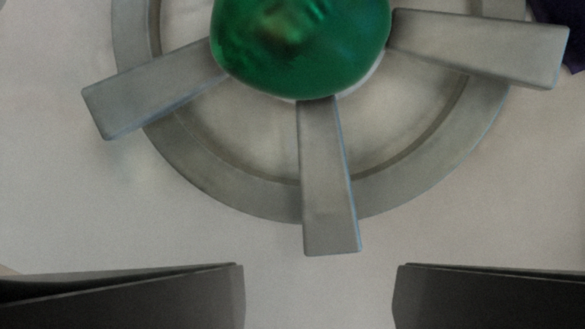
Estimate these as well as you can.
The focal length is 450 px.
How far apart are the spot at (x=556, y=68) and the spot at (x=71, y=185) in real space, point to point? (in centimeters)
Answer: 16.0 cm
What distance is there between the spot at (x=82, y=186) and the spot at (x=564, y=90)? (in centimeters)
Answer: 16.7 cm
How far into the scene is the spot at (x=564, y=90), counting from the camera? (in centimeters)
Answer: 14.4 cm
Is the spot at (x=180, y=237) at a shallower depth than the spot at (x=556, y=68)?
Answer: No
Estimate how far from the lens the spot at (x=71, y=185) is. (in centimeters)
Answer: 16.5 cm
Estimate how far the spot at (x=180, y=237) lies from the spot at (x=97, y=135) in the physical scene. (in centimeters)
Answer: 4.7 cm
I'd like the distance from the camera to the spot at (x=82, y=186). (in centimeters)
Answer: 16.5 cm
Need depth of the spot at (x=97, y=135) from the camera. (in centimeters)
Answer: 16.2 cm
